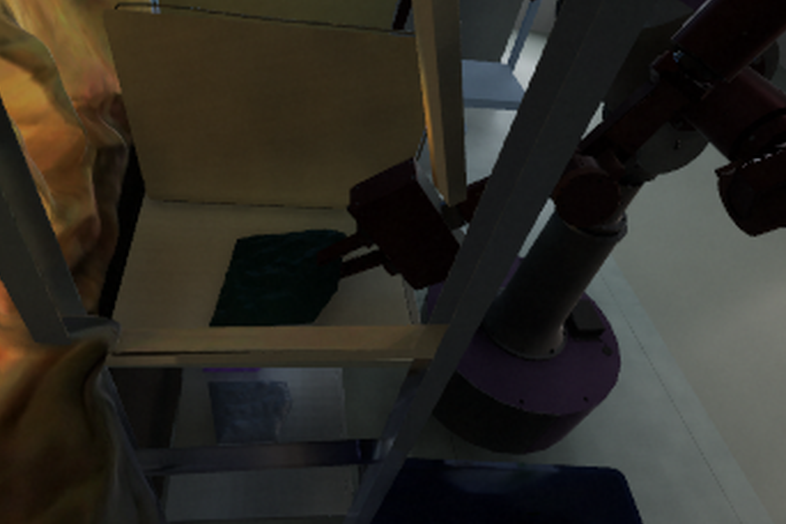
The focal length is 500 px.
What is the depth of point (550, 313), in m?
1.280
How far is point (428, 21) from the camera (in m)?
0.282
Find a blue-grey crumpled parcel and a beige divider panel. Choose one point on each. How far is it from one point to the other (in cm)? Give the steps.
Blue-grey crumpled parcel: pixel (258, 414), depth ≈ 111.5 cm
Beige divider panel: pixel (283, 125), depth ≈ 66.0 cm
Gap across the image ≈ 53.5 cm
Depth gap = 111.5 - 66.0 = 45.5 cm
Distance = √(gap across the image² + depth gap²) = √(53.5² + 45.5²) = 70.2 cm
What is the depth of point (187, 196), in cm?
75.8
